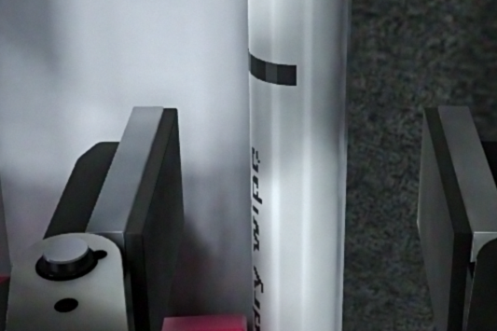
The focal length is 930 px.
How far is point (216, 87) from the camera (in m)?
0.167
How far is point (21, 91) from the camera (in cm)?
17.5
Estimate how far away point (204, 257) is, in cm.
18.1
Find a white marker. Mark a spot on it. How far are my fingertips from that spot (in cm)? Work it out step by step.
Where the fingertips would meet: at (301, 169), depth ≈ 15.6 cm
White marker: at (282, 125), depth ≈ 14.9 cm
Ahead = object depth − fingertip depth = 14.9 − 15.6 = -0.7 cm
Right of the fingertips ≈ -0.3 cm
Down from the fingertips ≈ -0.8 cm
Total distance = √(ahead² + right² + down²) = √((-0.7)² + (-0.3)² + (-0.8)²) = 1.1 cm
